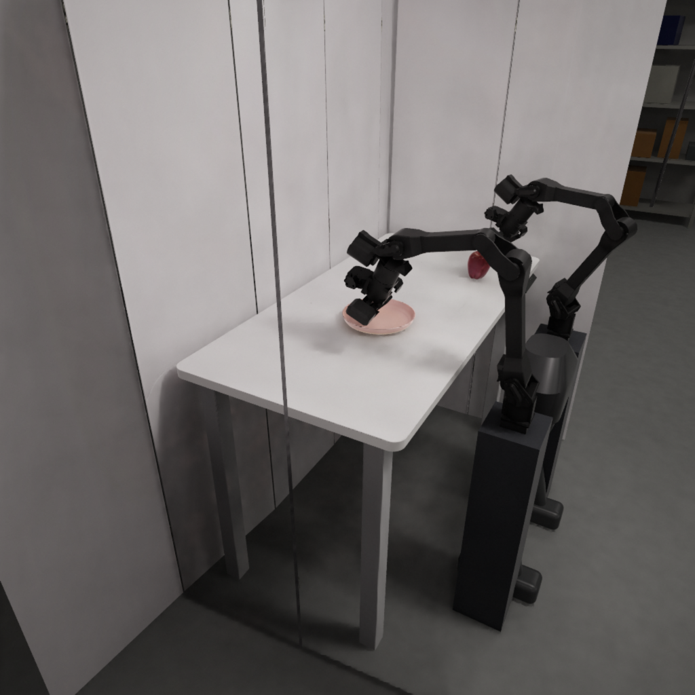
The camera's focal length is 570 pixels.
Let me check the distance from pixel (575, 232) to pixel (46, 375). Answer in centimeters.

166

Please determine whether pixel (163, 292) is closer to the camera than pixel (12, 181). Reply YES or NO.

NO

Say which is more distant from the camera: pixel (244, 393) or pixel (610, 643).

pixel (610, 643)

How far off is pixel (575, 232) from whoever took this picture? Answer in centimeters.

193

Estimate the camera's range to pixel (136, 584). Answer in centimeters.

149

